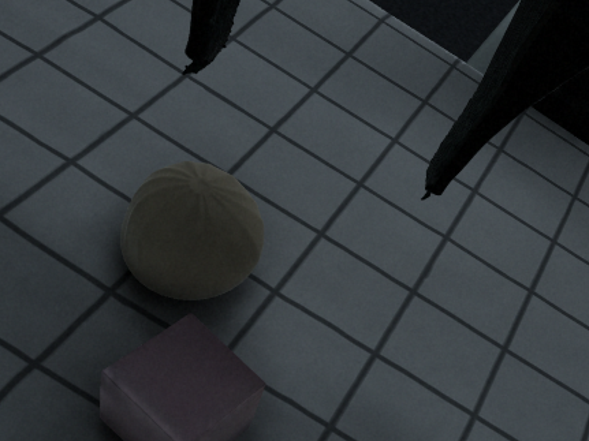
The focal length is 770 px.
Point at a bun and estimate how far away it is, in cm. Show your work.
Position in the image: (186, 216)
Edge pixels: (130, 202), (256, 265)
Size in pixels = sqrt((256 - 130)^2 + (265 - 202)^2) = 141 px
Physical size: about 4.9 cm
Depth = focal length * physical size / size in pixels = 770 * 4.9 / 141 = 26.8 cm
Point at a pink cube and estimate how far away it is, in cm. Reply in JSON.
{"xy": [152, 406], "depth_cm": 22.8}
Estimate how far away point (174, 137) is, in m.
0.33
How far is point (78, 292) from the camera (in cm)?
27.6
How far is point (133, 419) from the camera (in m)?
0.23
